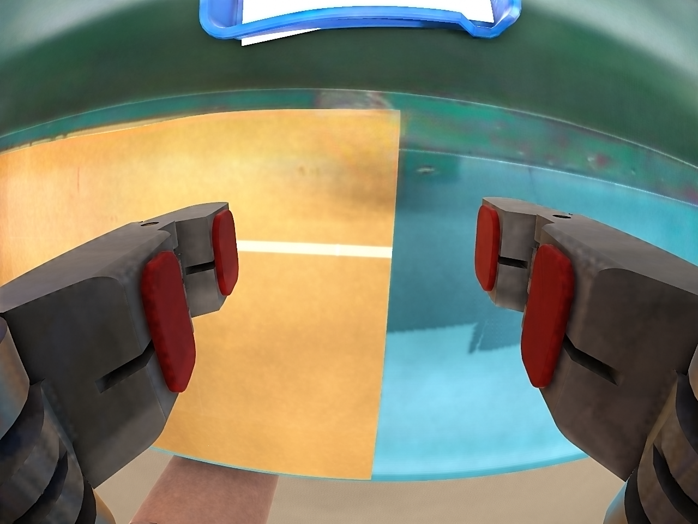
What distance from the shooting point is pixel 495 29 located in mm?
196

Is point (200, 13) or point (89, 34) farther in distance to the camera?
point (89, 34)

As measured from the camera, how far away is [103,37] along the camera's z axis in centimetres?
22.1

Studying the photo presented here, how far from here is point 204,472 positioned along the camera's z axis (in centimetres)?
32.4

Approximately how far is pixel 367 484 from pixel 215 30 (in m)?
1.507

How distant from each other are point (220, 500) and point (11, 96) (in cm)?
53.9

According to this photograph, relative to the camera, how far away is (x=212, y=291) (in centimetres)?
11.3

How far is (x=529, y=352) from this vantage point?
0.072 meters

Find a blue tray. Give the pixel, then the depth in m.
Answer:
(224, 22), 0.205 m

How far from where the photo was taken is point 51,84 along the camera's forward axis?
22.9 centimetres

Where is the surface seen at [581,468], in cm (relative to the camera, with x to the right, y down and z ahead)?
(116.4, 103.6, 120.6)

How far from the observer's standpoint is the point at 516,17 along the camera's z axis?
180 millimetres

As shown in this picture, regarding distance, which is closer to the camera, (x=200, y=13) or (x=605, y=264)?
(x=605, y=264)

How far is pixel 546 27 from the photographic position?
0.700ft

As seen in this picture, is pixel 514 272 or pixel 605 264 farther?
pixel 514 272

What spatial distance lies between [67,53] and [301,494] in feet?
5.237

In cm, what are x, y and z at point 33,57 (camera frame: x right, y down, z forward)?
(-36.8, -23.8, 22.1)

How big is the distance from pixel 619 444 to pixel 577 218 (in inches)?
2.58
